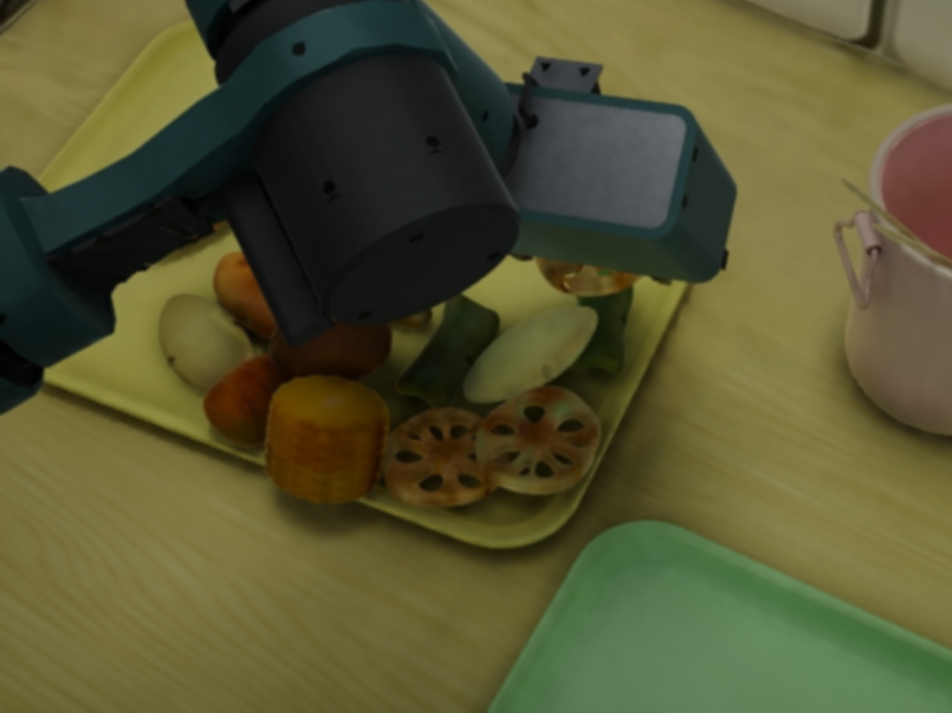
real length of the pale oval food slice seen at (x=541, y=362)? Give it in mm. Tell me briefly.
About 68 mm, I think.
